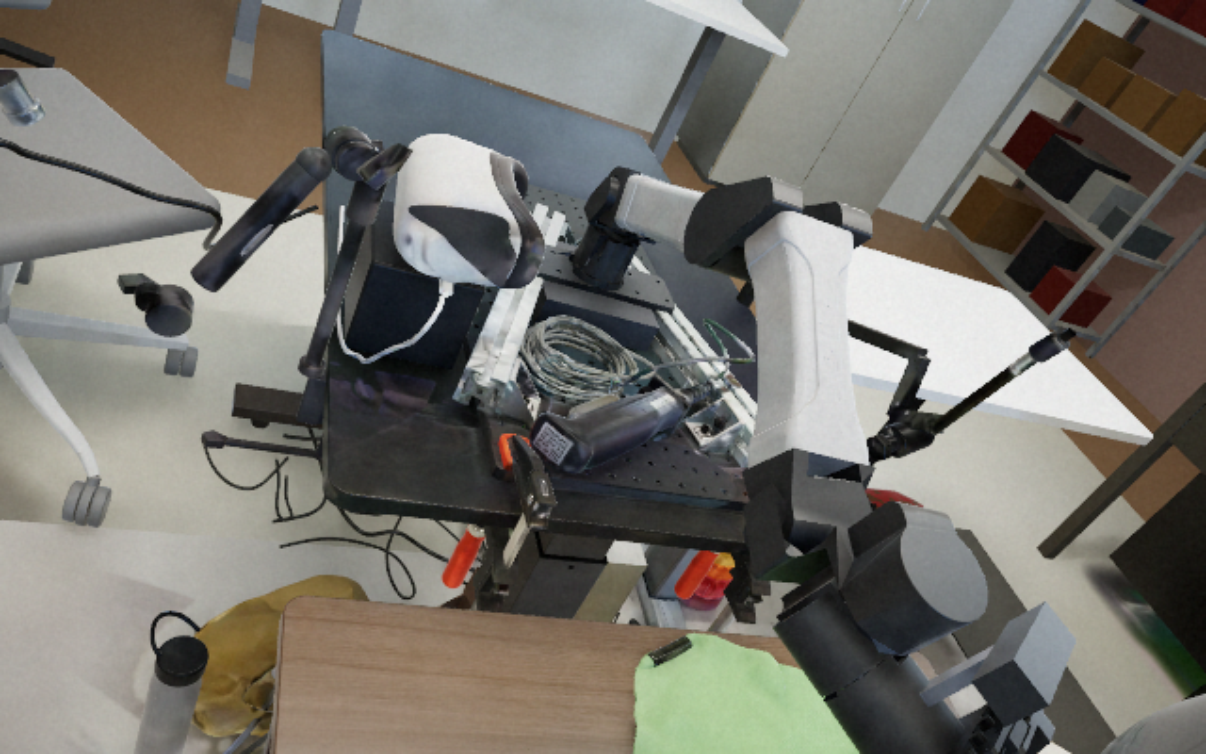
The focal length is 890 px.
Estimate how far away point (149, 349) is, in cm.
177.0
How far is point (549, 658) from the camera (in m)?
0.703
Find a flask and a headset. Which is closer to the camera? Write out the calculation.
Flask: at (159, 722), depth ≈ 108.9 cm
Headset: at (443, 215), depth ≈ 71.4 cm
Comparison: 71.4 < 108.9
Closer: headset
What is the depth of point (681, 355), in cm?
100.3
